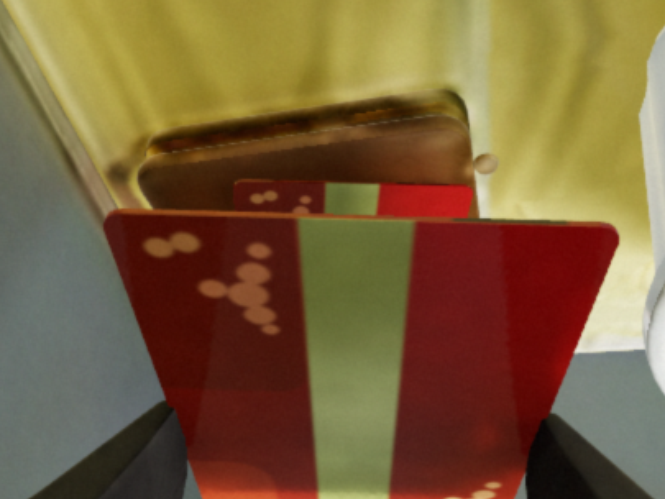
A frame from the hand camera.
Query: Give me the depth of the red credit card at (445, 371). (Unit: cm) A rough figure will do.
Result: Approximately 10 centimeters.
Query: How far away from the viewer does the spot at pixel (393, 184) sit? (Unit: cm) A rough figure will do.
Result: It's roughly 17 centimeters from the lens.
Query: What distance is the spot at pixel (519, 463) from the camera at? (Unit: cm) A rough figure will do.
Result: Close to 12 centimeters.
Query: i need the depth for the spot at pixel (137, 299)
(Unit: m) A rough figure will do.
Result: Depth: 0.09 meters.
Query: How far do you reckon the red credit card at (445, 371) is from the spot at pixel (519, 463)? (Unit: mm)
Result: Estimated: 30 millimeters.
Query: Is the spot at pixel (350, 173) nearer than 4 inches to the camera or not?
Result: No
